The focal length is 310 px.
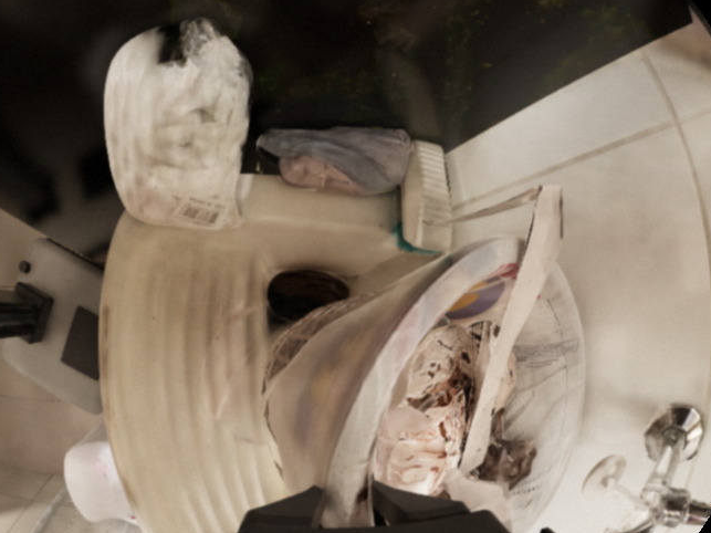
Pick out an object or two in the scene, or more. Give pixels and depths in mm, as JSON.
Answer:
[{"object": "white scrub brush", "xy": [431, 197], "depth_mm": 335}, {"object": "long pale paper strip", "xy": [547, 246], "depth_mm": 178}]

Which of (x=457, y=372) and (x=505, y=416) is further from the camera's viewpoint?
(x=505, y=416)

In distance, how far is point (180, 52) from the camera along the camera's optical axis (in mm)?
149

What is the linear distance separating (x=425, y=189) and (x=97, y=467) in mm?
995

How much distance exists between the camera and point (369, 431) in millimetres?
104

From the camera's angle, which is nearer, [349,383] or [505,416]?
[349,383]

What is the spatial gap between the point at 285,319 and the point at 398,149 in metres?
0.313

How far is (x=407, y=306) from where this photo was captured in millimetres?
121

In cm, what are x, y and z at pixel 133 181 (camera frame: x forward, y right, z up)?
(19.9, -17.7, 7.0)

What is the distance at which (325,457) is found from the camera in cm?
10.6

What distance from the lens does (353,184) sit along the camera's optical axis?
0.337m

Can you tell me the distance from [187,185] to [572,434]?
0.404 meters

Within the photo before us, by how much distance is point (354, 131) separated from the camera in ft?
1.043

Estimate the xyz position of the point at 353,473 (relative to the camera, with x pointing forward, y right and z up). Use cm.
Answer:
(9.6, 0.1, -7.5)

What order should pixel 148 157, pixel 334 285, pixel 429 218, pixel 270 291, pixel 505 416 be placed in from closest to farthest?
1. pixel 148 157
2. pixel 505 416
3. pixel 429 218
4. pixel 270 291
5. pixel 334 285

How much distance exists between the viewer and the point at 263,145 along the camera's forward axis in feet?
1.008

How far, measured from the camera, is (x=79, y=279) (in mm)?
703

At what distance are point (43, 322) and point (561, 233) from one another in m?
1.187
